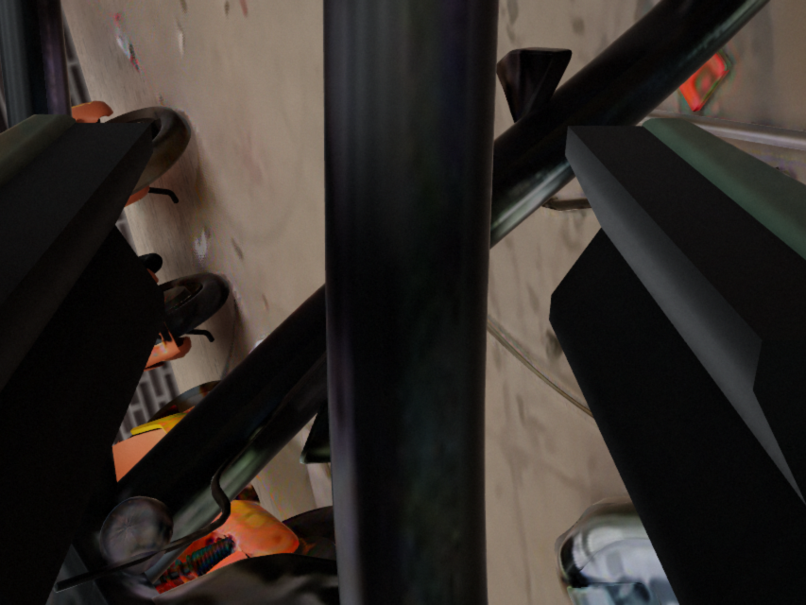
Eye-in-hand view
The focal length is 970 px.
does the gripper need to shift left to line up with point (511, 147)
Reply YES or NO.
NO
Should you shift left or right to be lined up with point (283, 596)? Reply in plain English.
Aligning the TCP with point (283, 596) requires a shift to the left.
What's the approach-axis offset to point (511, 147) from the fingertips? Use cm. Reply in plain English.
In the gripper's forward direction, the gap from the tips to point (511, 147) measures 26.2 cm.
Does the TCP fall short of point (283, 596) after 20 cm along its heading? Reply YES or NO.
NO
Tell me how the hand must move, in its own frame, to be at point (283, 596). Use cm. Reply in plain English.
Using the gripper's own axes, the move from the fingertips to point (283, 596) is 1.8 cm left, 13.9 cm down and 10.6 cm forward.
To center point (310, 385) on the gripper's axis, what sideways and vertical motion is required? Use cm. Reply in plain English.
The in-plane displacement from the gripper axis to point (310, 385) amounts to 1.4 cm left and 12.3 cm down.
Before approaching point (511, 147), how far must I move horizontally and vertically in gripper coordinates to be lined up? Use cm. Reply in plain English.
In the gripper's own frame, pointing the fingers straight at point (511, 147) calls for a shift of 6.1 cm right and 5.9 cm down.
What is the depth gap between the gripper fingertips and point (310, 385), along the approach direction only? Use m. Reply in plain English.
Measured along the approach axis, the fingertips are short of point (310, 385) by 0.193 m.
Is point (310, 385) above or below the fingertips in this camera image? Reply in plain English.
In the camera image, point (310, 385) is below the fingertips.
